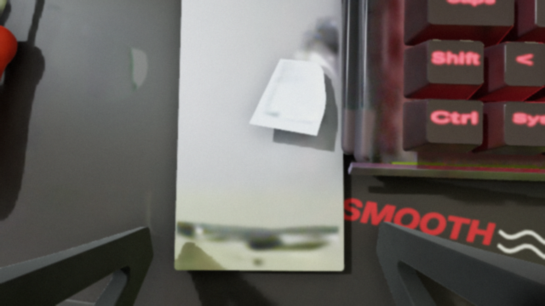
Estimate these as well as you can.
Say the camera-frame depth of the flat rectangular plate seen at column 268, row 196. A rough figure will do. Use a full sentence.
The depth at the flat rectangular plate seen at column 268, row 196 is 4 in.
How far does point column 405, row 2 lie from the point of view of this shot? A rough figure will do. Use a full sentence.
The distance between the lens and point column 405, row 2 is 3 in.
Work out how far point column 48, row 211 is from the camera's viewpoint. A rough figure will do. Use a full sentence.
Seen from the camera, point column 48, row 211 lies at a depth of 4 in.
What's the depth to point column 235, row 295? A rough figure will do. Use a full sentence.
The distance from the camera to point column 235, row 295 is 4 in.
